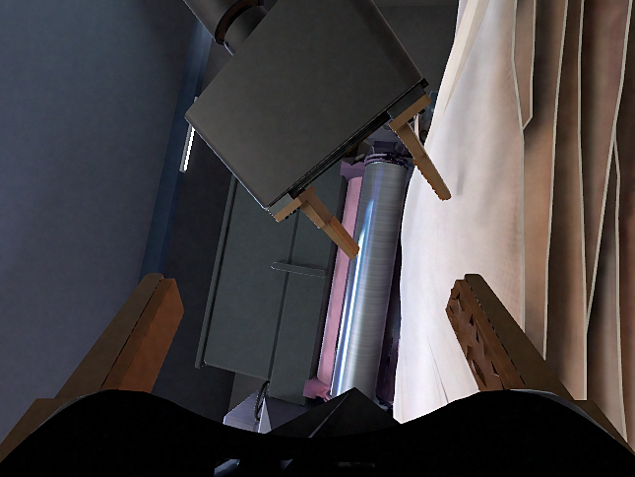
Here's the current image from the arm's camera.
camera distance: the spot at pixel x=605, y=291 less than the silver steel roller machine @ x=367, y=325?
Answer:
Yes.
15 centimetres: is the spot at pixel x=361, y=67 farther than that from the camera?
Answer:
Yes.
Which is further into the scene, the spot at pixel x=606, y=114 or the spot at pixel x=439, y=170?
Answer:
The spot at pixel x=439, y=170.
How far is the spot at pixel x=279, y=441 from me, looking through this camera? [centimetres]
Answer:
1.6 centimetres.
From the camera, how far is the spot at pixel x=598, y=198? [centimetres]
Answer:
11.4 centimetres.
